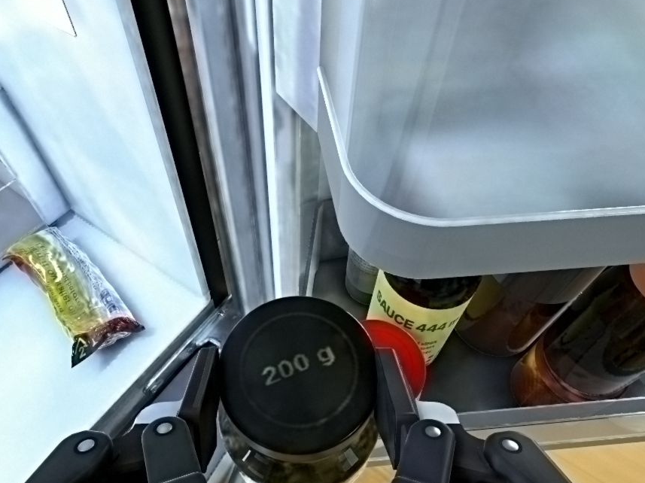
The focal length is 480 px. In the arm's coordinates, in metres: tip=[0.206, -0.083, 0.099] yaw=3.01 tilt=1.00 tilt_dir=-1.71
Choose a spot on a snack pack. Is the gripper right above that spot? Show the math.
Snack pack: pixel (92, 297)
Going straight down, the gripper lands at: (298, 366)
Offset right in the picture ≈ -0.190 m
Offset up in the picture ≈ 0.152 m
Picture right, in the arm's axes = (cos(yaw), sin(yaw)) = (cos(3.01), sin(3.01)) = (-0.991, 0.131)
Picture up, in the arm's axes = (-sin(yaw), cos(yaw)) = (-0.131, -0.991)
Move = offset right × picture right + offset up × picture up = -0.190 × (-0.991, 0.131) + 0.152 × (-0.131, -0.991) = (0.168, -0.176) m
Goal = tip + move = (0.206, -0.083) + (0.168, -0.176) = (0.374, -0.259) m
Distance to move = √(0.168² + (-0.176)²) = 0.243 m
Lined up (within 0.02 m)? 0.243 ≥ 0.02, so no
